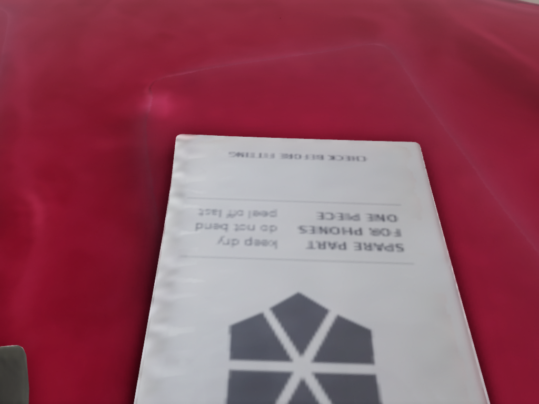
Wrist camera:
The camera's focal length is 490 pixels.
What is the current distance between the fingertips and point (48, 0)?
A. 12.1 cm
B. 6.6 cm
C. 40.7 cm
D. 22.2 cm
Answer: D
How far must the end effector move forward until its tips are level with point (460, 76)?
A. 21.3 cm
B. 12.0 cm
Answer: B
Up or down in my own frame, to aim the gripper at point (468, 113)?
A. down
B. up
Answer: B
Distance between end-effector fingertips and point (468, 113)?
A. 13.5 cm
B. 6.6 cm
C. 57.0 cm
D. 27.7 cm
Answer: A
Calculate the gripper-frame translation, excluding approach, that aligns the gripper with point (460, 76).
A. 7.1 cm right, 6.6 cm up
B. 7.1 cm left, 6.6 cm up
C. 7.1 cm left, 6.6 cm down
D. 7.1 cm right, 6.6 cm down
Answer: A
